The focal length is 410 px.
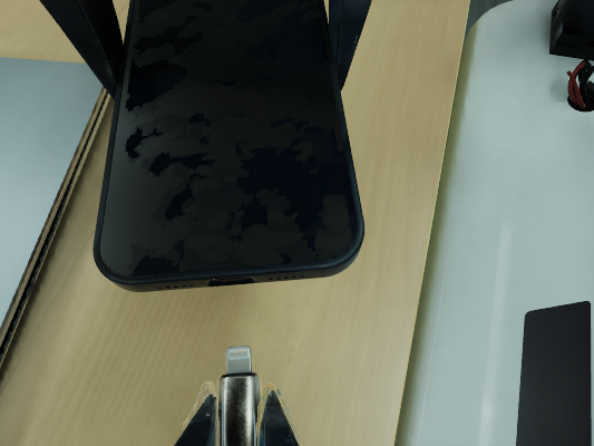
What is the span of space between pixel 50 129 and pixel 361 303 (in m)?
0.22

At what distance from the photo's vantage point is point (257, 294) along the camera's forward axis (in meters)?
0.23

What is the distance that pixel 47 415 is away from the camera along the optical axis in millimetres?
202

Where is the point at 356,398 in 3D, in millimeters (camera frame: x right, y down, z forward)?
(30, 89, 207)

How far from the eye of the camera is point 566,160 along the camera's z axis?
275 mm

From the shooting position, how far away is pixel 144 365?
0.21 meters

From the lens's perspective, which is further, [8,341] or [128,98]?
[8,341]

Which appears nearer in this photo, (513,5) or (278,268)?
(278,268)

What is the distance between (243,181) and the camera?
0.418 feet

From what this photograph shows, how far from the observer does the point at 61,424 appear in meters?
0.20

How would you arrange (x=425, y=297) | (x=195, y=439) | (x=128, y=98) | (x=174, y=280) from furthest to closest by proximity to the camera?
(x=425, y=297) > (x=128, y=98) > (x=174, y=280) > (x=195, y=439)

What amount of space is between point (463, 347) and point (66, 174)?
0.821 ft

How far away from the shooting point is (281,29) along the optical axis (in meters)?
0.16

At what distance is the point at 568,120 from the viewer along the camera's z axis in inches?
11.40

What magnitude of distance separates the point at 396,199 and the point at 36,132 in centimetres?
23.4

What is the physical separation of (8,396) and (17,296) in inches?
2.05

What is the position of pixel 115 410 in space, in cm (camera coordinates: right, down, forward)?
(-9.3, 9.6, 20.3)
